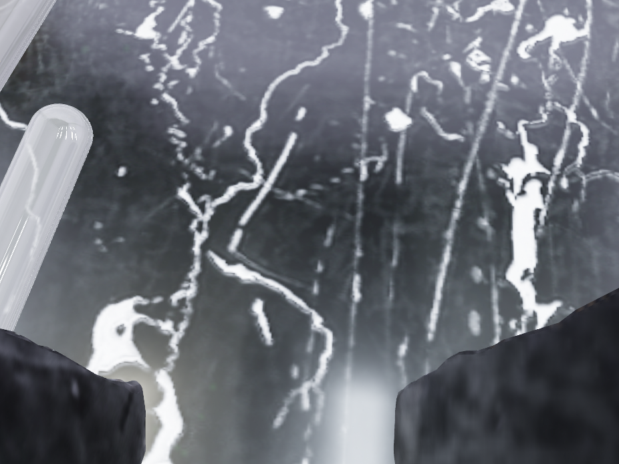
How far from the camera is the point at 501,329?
130mm

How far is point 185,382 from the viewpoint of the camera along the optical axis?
0.413 feet

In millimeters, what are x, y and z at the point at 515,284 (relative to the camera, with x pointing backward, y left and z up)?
(-133, -52, -13)

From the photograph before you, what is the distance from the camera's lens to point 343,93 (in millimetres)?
147

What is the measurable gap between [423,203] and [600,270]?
4.7cm

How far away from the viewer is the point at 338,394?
0.125 meters

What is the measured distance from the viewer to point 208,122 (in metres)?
0.144

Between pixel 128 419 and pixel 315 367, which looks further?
pixel 315 367

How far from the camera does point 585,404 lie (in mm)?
30

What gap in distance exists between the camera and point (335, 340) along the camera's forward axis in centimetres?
12.9

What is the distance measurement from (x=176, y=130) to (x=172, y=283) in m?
0.042

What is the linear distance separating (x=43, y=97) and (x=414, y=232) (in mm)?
108

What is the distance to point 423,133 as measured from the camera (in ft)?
0.472

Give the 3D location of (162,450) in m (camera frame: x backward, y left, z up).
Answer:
(-0.122, 0.034, -0.050)

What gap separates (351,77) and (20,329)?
0.108m

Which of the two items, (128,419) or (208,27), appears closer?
(128,419)

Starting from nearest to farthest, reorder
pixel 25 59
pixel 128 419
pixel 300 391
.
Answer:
1. pixel 128 419
2. pixel 300 391
3. pixel 25 59

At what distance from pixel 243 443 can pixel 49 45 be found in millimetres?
121

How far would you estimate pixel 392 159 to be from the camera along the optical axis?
0.465 ft

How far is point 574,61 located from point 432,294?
80 millimetres

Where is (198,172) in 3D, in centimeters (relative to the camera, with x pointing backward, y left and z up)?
(-14.0, 3.0, 1.6)

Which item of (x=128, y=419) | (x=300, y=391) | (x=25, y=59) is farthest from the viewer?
(x=25, y=59)

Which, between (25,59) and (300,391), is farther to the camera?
(25,59)
